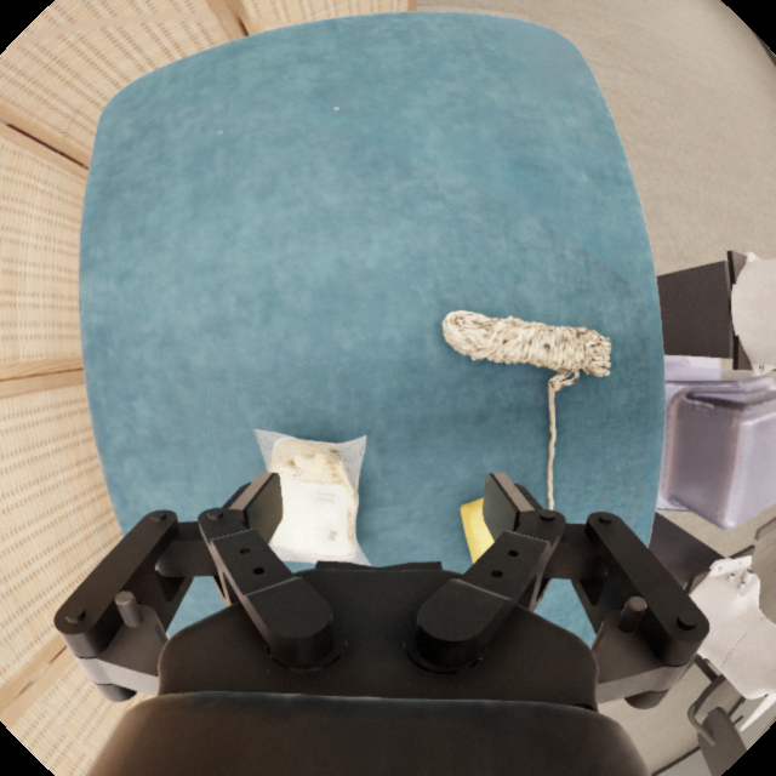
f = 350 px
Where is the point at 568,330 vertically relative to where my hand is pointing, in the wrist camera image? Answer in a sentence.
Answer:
Moving 7.4 cm up aligns it.
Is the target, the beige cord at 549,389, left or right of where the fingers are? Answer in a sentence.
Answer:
Pretty sure it's right.
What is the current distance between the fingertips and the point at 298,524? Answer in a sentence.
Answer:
I estimate 18.3 cm.
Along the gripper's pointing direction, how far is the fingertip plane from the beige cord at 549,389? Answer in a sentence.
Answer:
The beige cord at 549,389 is 17.3 cm ahead.
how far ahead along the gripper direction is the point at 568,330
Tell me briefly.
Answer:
15.8 cm.
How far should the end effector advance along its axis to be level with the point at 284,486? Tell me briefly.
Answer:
13.8 cm in the pointing direction.
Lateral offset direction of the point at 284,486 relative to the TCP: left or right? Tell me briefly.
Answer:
From what I can see, left.
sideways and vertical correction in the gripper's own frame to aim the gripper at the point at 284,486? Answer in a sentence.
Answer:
The in-plane displacement from the gripper axis to the point at 284,486 amounts to 8.9 cm to the left and 6.4 cm down.
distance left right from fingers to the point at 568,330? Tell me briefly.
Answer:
Roughly 16.7 cm to the right for the point at 568,330.
